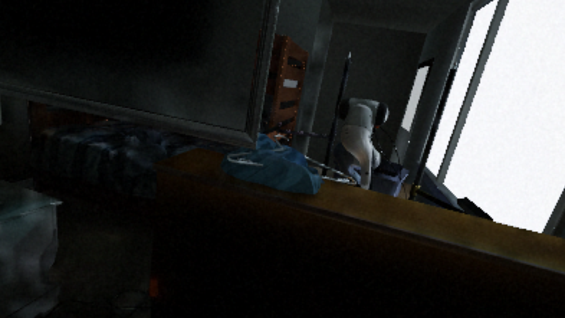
> For the blue cloth near 282,167 and the spot at pixel 273,117, which is farther from the camera?
[1] the spot at pixel 273,117
[2] the blue cloth near 282,167
[1] the spot at pixel 273,117
> So which is further, the spot at pixel 206,114 or the spot at pixel 74,100?
[1] the spot at pixel 74,100
[2] the spot at pixel 206,114
[1] the spot at pixel 74,100
> How far back from the lens is the spot at pixel 286,225?
[1] 310.7 cm
[2] 32.7 cm
[3] 146.6 cm
[4] 69.2 cm
[4] 69.2 cm
